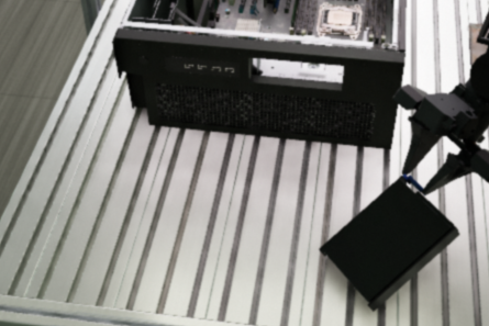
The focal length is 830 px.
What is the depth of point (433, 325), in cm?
103.8
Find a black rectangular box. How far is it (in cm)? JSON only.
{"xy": [387, 240], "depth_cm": 106.6}
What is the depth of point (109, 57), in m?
1.438
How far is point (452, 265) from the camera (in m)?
1.105
